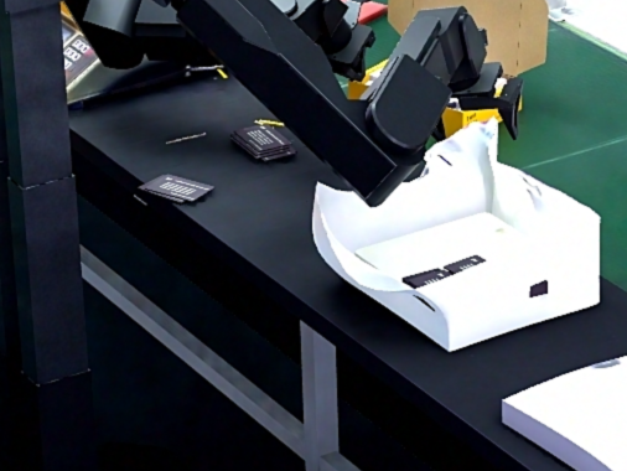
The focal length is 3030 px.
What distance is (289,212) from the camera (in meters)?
4.064

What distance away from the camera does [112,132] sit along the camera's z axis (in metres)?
4.322

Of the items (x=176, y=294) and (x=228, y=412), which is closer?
(x=228, y=412)

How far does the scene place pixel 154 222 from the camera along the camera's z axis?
19.054 feet

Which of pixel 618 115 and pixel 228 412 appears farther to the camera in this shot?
pixel 228 412

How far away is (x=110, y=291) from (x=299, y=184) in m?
1.075

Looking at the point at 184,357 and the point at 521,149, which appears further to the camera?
the point at 184,357

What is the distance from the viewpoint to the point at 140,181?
13.685 ft

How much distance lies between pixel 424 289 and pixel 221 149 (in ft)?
2.313

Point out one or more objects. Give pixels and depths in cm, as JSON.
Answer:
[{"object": "white container", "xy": [459, 164], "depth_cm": 392.1}]

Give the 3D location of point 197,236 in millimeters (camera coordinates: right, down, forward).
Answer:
(-155, 1, 4054)

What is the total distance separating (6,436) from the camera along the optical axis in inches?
162.94

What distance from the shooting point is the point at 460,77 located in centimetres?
393.2

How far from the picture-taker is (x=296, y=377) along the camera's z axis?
206.04 inches

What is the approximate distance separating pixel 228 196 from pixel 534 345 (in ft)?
1.950

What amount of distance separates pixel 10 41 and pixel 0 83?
0.131m

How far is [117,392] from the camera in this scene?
17.077 ft

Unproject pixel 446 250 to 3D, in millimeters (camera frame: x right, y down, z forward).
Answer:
(170, 20, 3854)
